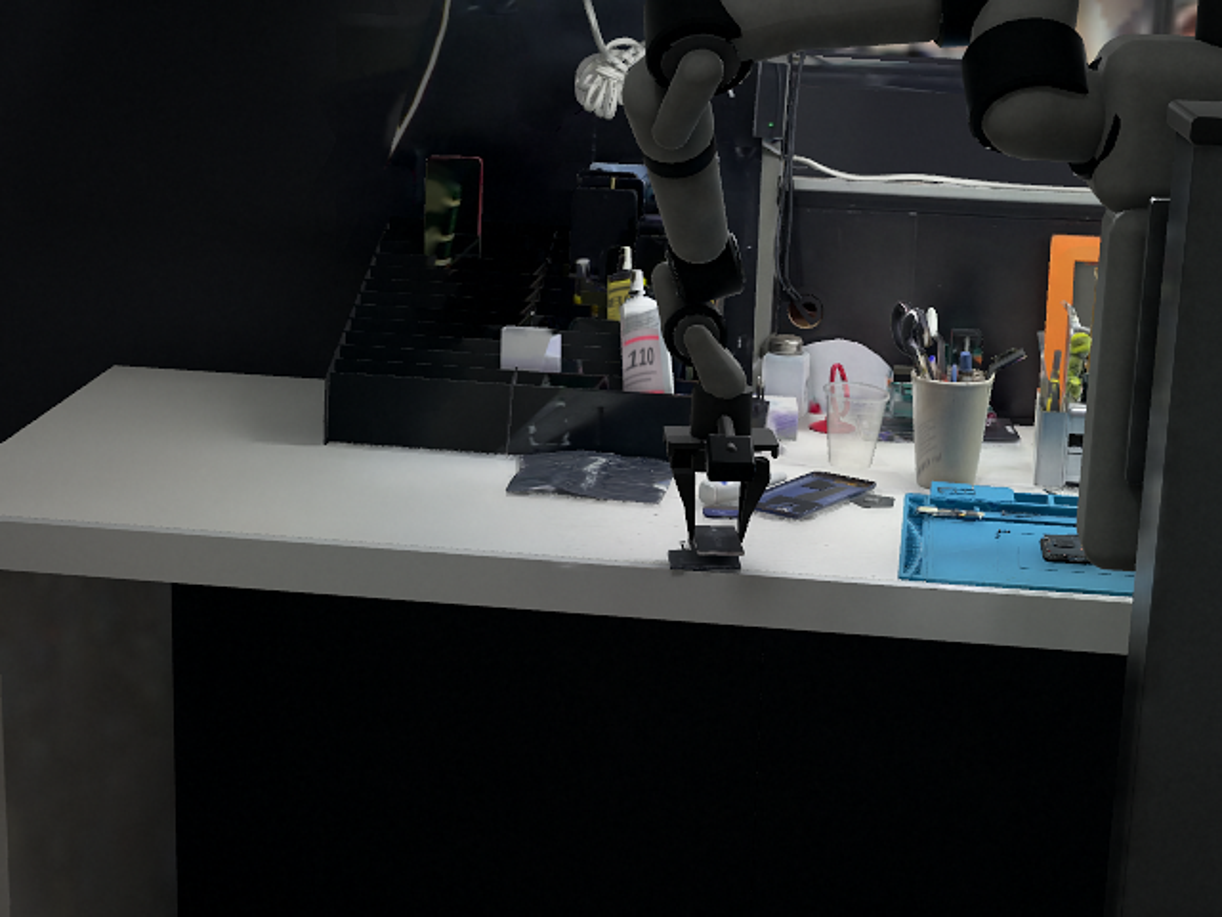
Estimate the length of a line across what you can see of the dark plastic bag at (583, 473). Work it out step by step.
Physical size ≈ 16.1 cm
Opposite edges: (519, 467), (670, 482)
Apparent size = sqrt((670 - 519)^2 + (482 - 467)^2) = 152 px
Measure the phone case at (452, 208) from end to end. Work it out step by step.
Physical size ≈ 11.4 cm
Opposite edges: (452, 255), (454, 156)
Apparent size = sqrt((454 - 452)^2 + (255 - 156)^2) = 99 px
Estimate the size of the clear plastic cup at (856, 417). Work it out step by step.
Physical size ≈ 10.0 cm
Opposite edges: (856, 382), (856, 469)
Apparent size = 469 - 382 = 87 px
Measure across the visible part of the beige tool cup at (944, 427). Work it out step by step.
Physical size ≈ 7.2 cm
Opposite edges: (915, 427), (984, 427)
Apparent size = 984 - 915 = 69 px
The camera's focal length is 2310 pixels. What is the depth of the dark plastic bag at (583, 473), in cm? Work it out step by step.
Distance from the camera = focal length * physical size / apparent size = 2310 * 16.1 / 152 = 244.7 cm
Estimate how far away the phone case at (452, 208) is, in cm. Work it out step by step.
Distance from the camera = focal length * physical size / apparent size = 2310 * 11.4 / 99 = 266.0 cm
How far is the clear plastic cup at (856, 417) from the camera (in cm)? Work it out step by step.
Distance from the camera = focal length * physical size / apparent size = 2310 * 10.0 / 87 = 265.5 cm
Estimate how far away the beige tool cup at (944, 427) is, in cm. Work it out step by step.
Distance from the camera = focal length * physical size / apparent size = 2310 * 7.2 / 69 = 241.0 cm
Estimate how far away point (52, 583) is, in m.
2.557
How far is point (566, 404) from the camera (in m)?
2.475
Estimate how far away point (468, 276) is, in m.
2.645
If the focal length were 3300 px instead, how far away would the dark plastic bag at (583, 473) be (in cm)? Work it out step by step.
Distance from the camera = focal length * physical size / apparent size = 3300 * 16.1 / 152 = 349.5 cm
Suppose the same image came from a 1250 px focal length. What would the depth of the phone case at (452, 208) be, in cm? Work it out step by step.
Distance from the camera = focal length * physical size / apparent size = 1250 * 11.4 / 99 = 143.9 cm
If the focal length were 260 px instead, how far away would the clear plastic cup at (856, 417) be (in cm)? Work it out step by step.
Distance from the camera = focal length * physical size / apparent size = 260 * 10.0 / 87 = 29.9 cm
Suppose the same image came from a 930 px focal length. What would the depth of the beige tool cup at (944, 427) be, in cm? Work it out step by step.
Distance from the camera = focal length * physical size / apparent size = 930 * 7.2 / 69 = 97.0 cm
